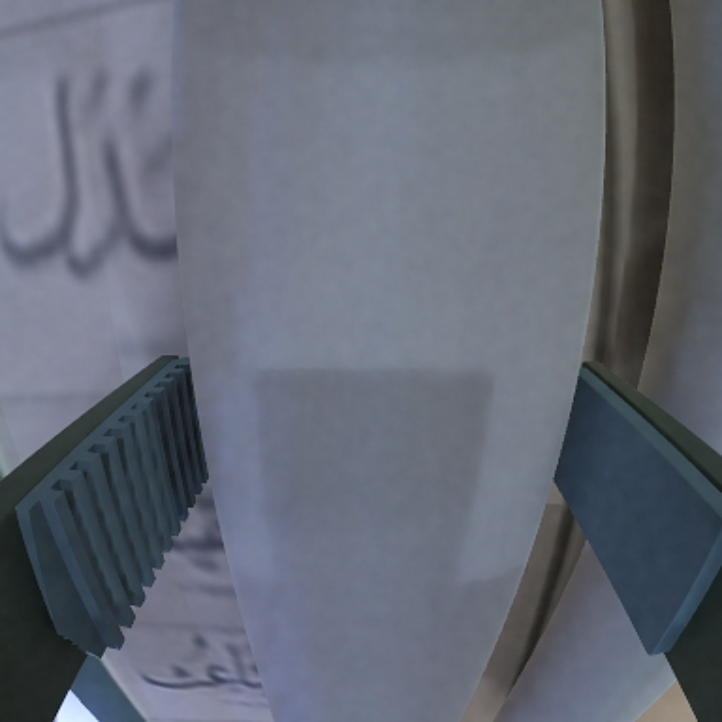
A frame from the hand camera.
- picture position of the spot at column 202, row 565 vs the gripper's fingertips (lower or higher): lower
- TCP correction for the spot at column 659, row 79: right 6.3 cm, then up 7.2 cm
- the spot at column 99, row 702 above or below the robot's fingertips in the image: below
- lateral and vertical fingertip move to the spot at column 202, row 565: left 4.3 cm, then down 4.6 cm
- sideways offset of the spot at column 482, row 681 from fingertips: right 4.7 cm
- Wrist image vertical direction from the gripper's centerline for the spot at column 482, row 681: down
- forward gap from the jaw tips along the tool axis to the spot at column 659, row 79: 2.0 cm
